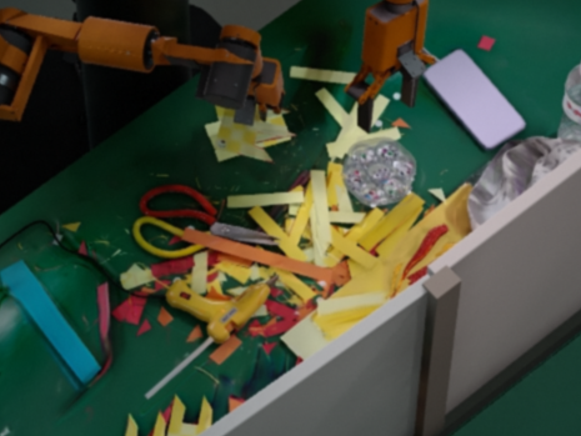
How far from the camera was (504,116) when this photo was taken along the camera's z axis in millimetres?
4537

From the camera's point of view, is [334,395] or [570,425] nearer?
[334,395]

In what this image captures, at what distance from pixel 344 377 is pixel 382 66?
1.618ft

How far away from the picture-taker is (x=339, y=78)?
457.3 centimetres

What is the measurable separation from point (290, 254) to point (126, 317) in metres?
0.24

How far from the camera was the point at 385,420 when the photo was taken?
4.16 meters

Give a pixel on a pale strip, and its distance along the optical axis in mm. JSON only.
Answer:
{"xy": [327, 305], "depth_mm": 4400}

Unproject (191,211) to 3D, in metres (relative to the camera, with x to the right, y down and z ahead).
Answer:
(-0.135, -0.009, 4.462)

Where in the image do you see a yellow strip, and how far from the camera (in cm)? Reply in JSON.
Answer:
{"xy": [371, 236], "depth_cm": 445.3}

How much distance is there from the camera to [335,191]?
4490mm

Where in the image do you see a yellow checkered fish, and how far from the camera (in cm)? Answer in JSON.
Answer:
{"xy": [190, 431], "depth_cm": 430.6}

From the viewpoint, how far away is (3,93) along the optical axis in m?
4.17

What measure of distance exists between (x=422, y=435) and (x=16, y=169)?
928mm

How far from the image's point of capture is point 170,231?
4453 mm

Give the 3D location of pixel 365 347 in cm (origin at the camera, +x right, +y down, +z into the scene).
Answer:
(9.0, 15.6, 391.0)

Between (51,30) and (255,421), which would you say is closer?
(255,421)

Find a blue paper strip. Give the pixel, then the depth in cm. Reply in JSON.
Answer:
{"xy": [64, 337], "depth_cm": 437.9}

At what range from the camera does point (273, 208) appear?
176.02 inches

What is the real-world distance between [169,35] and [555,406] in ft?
2.42

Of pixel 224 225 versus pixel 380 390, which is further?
pixel 224 225

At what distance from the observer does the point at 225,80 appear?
4112mm
